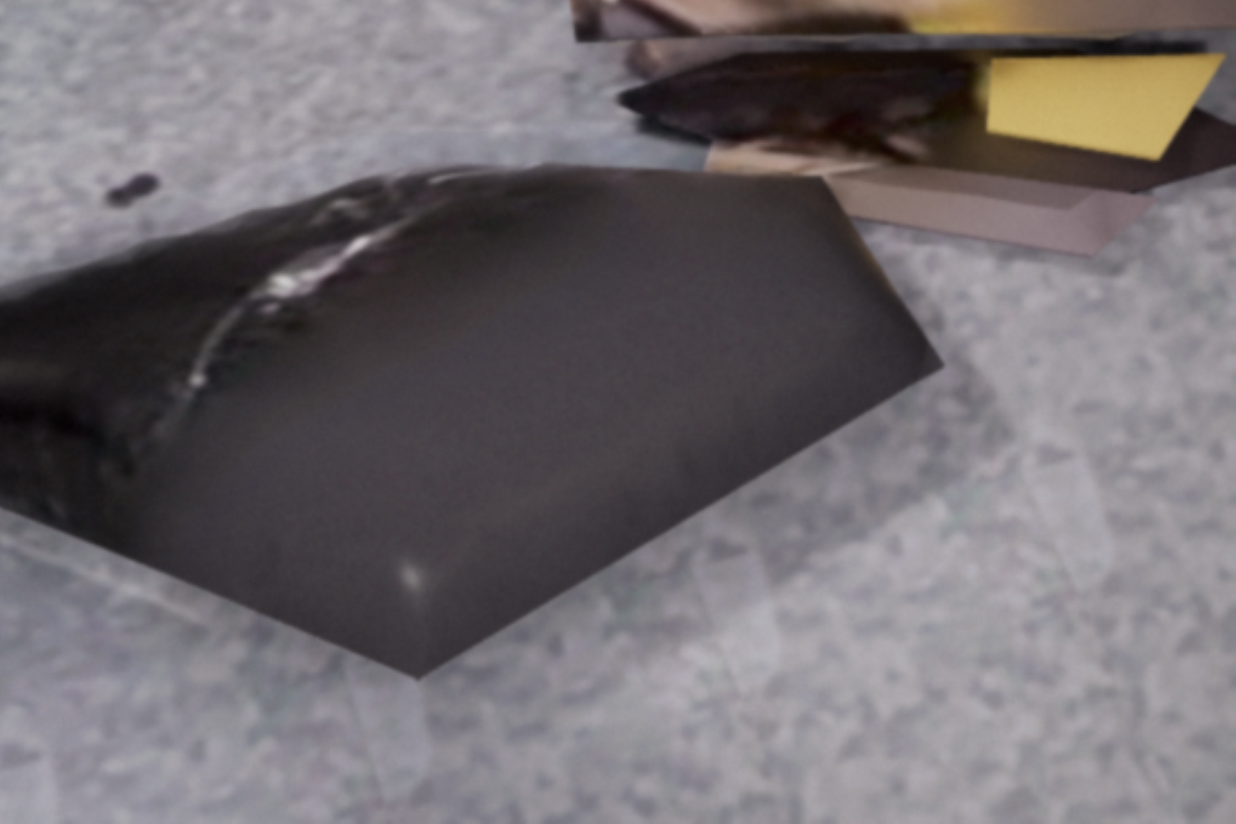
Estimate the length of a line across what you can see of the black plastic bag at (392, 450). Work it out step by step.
Actual size ≈ 14.9 cm
Opposite edges: (318, 193), (453, 659)
Size in pixels = sqrt((453 - 318)^2 + (659 - 193)^2) = 485 px
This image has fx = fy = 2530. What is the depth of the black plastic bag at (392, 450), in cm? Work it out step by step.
Depth = focal length * actual size / size in pixels = 2530 * 14.9 / 485 = 77.7 cm
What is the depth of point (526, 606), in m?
0.721
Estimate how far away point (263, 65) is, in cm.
85.4
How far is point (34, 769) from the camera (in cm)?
72.7
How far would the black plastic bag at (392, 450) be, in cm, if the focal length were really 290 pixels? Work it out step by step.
Depth = focal length * actual size / size in pixels = 290 * 14.9 / 485 = 8.9 cm
